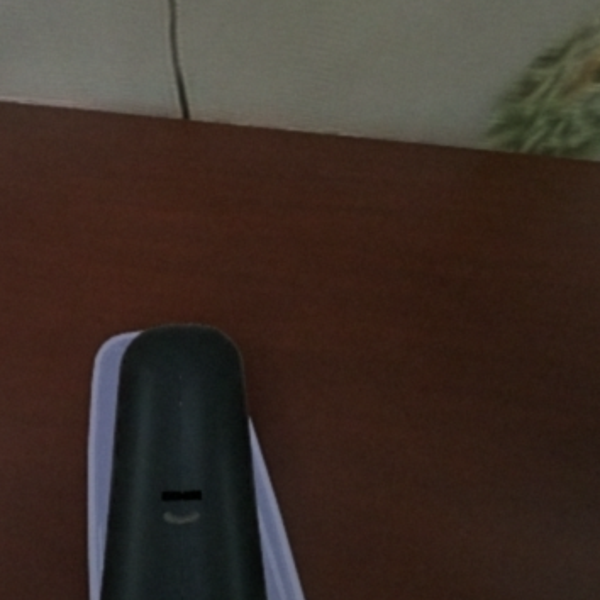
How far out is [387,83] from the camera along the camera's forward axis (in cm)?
28.0

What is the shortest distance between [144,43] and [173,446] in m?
0.252

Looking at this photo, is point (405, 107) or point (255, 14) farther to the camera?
point (405, 107)

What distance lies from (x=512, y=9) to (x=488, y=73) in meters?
0.029

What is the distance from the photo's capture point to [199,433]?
3.71 inches

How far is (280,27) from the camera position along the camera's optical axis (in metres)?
0.252

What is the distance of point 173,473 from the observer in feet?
0.278

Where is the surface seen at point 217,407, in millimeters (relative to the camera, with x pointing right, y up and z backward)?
(-28, -33, -102)

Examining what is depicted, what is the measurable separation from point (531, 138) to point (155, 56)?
0.773ft

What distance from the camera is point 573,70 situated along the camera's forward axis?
0.286 m

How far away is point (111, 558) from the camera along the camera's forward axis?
0.232ft

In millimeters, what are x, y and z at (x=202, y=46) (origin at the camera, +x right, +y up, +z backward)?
(-73, 140, -251)

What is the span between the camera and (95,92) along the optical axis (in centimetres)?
26.9

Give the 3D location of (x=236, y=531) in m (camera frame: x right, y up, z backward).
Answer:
(-0.019, -0.058, -0.083)

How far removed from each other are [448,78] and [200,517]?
0.274 m

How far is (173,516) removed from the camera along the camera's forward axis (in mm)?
78

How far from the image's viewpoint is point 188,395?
0.329ft

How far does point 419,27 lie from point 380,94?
3.4 centimetres

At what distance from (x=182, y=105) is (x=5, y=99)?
138 mm
